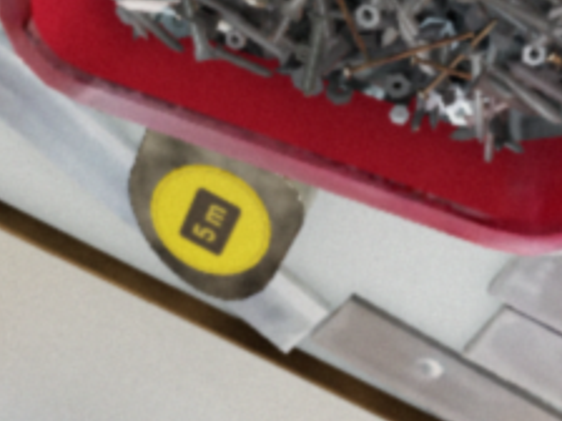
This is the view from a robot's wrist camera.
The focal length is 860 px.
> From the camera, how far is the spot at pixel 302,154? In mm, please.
221 mm
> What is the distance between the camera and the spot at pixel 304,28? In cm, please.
22.6 cm
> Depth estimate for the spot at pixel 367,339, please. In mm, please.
334 mm
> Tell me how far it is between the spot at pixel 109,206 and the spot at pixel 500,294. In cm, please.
15.2 cm
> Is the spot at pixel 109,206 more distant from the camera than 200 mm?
yes
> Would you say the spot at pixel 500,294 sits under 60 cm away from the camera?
yes
